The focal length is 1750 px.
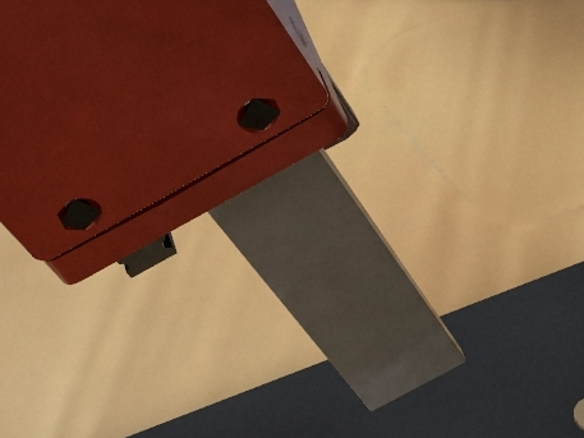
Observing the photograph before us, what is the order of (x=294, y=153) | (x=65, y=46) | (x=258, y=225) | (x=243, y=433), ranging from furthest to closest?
(x=243, y=433) → (x=258, y=225) → (x=294, y=153) → (x=65, y=46)

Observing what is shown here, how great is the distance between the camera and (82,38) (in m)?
0.199

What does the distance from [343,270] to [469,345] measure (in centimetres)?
17.3

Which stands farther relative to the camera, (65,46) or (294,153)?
(294,153)

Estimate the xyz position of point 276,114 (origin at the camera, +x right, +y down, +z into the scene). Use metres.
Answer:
(-0.002, -0.013, 0.214)

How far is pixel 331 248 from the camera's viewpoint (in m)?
0.295

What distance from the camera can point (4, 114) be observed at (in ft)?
0.667

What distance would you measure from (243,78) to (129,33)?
16 millimetres

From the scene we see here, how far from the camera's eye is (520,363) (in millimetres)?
461

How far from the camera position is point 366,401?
0.328 metres

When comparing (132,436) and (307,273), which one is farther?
(132,436)

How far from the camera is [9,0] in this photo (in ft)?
0.632

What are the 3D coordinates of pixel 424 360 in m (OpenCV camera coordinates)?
(0.025, 0.026, 0.324)

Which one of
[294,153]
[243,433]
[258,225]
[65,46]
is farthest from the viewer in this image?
[243,433]

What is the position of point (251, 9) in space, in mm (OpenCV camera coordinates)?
(-5, -24, 202)

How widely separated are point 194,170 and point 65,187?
16mm

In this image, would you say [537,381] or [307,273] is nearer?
[307,273]

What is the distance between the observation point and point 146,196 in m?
0.218

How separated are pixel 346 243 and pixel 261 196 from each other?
0.070ft

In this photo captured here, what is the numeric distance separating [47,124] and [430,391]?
0.862 feet

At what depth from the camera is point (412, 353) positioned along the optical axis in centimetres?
32.2

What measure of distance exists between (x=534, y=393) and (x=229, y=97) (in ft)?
0.852

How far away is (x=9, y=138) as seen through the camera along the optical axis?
0.206 metres
